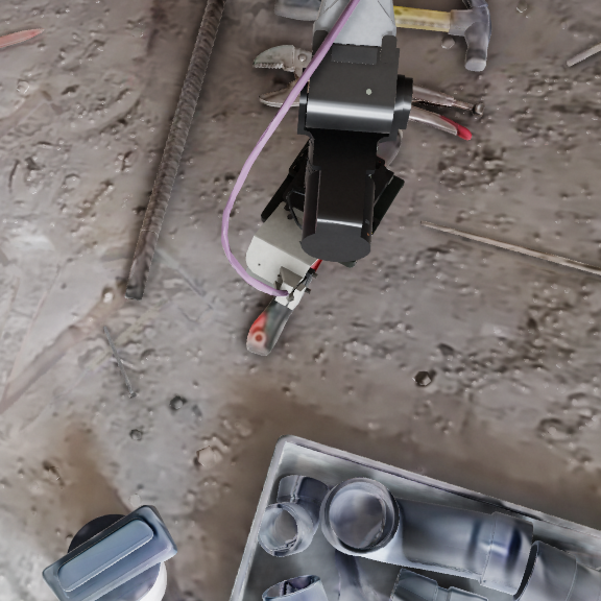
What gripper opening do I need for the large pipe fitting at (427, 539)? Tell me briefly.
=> Approximately 0.056 metres.
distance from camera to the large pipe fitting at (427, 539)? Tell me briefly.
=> Somewhere near 1.017 metres.
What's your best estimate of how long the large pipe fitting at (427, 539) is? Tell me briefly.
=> It's 0.174 metres long.
